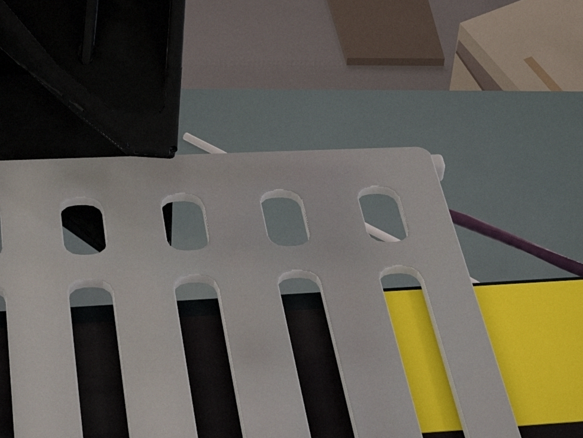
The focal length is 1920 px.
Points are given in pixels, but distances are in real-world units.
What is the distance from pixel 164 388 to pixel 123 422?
0.041 ft

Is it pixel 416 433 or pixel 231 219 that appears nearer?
pixel 416 433

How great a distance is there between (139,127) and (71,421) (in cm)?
7.7

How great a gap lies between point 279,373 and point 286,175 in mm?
71

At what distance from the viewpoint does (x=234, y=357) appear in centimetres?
44.9

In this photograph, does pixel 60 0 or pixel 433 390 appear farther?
pixel 60 0

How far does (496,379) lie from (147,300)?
0.280ft

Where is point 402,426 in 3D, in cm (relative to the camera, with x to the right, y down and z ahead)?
(2.5, 4.7, 43.7)

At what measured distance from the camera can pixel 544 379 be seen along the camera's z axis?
459mm

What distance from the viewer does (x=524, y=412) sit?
451 millimetres

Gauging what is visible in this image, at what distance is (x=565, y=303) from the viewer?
0.479 m

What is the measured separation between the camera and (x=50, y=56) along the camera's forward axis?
47.9cm

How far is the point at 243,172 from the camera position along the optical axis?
0.498 m

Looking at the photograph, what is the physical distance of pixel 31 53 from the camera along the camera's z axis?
1.561 ft

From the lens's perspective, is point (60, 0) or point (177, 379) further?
point (60, 0)

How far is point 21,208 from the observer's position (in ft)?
1.577

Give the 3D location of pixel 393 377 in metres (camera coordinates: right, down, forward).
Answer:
(0.024, 0.037, 0.449)

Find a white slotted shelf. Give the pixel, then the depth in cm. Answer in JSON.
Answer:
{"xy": [341, 239], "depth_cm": 48.2}
